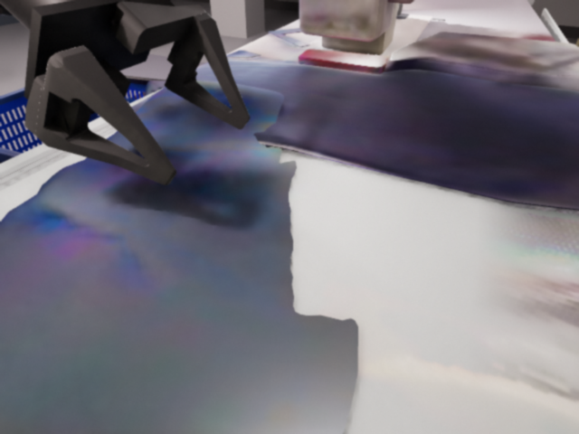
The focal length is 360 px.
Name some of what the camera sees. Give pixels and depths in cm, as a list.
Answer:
- dark navy cloth [503,120]: 41.1 cm
- red phone [308,55]: 59.3 cm

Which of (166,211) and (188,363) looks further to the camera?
(166,211)

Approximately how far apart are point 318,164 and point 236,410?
232 millimetres

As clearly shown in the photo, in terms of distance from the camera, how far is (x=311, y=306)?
21.4cm

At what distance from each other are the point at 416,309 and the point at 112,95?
207 millimetres

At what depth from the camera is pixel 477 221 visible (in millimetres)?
278

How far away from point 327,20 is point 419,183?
0.372m

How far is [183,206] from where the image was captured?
27.2cm

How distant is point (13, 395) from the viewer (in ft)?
0.542

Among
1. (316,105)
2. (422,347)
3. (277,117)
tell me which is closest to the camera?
(422,347)

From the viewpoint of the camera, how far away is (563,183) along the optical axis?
30.9 centimetres

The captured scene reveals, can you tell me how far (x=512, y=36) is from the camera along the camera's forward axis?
78.3 centimetres

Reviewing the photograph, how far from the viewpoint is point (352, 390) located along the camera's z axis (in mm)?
173

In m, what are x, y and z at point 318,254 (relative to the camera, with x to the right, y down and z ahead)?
(0.020, 0.026, 0.248)

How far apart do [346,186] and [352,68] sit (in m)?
0.324

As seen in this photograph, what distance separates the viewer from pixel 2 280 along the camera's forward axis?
0.704 ft

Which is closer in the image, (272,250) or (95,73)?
(95,73)

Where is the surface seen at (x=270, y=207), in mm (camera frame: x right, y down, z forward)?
(-15, -7, 282)
